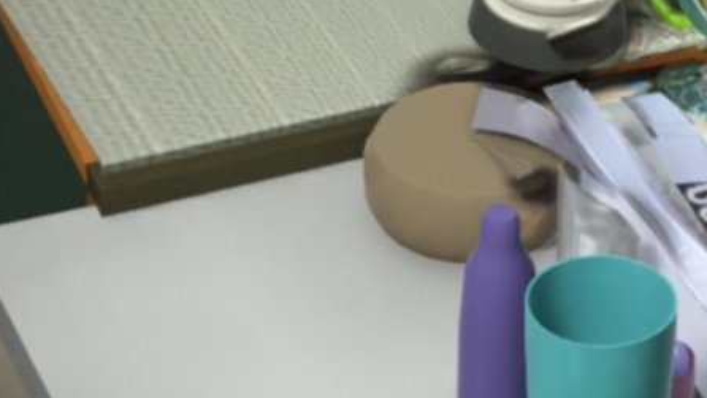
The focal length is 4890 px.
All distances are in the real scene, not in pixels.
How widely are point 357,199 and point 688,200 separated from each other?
0.198 meters

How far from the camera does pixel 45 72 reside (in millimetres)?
2862

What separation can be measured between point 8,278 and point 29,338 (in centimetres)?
5.7

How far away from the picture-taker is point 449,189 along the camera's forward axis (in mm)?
2734

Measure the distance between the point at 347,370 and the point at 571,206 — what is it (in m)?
0.153

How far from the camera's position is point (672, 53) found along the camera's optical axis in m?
2.893

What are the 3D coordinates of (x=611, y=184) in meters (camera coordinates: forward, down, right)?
(2.751, -0.008, 0.145)

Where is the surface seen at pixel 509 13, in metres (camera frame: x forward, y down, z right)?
(2.844, -0.108, 0.091)

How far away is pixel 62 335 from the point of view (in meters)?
2.706

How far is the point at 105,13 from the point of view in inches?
114.70

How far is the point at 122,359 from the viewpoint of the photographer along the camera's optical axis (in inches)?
105.83

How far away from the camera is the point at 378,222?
9.132 ft

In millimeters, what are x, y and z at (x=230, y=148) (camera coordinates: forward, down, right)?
(2815, -29, -71)

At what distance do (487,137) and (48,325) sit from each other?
27.4cm

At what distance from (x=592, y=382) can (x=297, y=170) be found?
1.345ft

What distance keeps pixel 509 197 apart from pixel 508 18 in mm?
153

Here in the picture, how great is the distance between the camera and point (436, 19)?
2902 millimetres

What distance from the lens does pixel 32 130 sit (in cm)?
419.7
